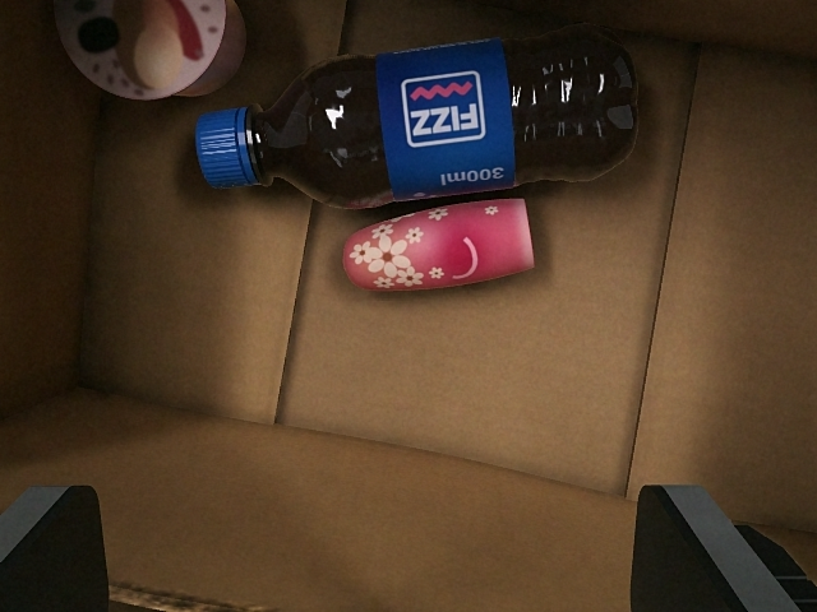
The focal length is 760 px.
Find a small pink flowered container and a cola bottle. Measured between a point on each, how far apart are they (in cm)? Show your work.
Small pink flowered container: pixel (456, 249), depth ≈ 29.4 cm
Cola bottle: pixel (455, 92), depth ≈ 26.3 cm
Gap in the image plane ≈ 5.2 cm
Depth gap = 29.4 - 26.3 = 3.1 cm
Straight-line distance = √(gap in the image plane² + depth gap²) = √(5.2² + 3.1²) = 6.1 cm
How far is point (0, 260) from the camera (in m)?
0.264
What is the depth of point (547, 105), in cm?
26.2
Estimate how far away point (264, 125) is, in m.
0.283
